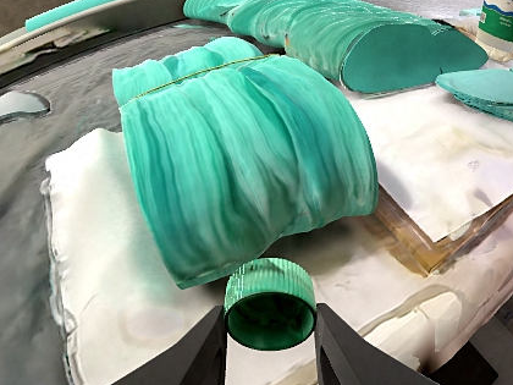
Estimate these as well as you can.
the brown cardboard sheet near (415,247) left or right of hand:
right
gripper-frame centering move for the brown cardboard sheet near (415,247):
right: 3.3 in, down: 0.5 in
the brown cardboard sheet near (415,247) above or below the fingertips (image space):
above
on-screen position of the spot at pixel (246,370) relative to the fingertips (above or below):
below
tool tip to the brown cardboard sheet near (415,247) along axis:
2.6 in
